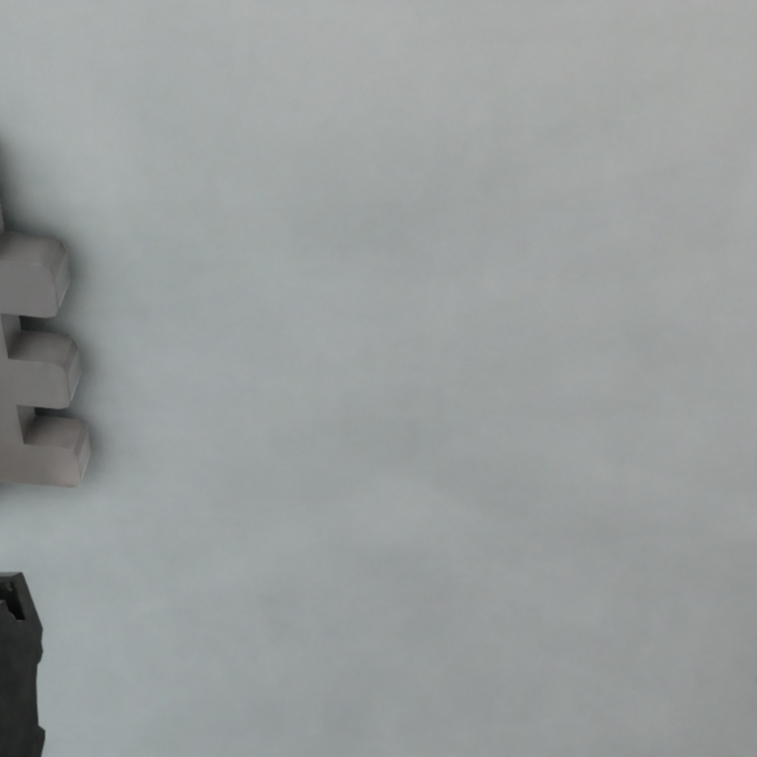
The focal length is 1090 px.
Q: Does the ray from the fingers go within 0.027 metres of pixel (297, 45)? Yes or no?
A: no
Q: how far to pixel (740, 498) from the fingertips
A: 0.058 metres
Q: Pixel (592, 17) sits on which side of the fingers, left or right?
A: right
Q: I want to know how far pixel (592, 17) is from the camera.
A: 0.097 metres
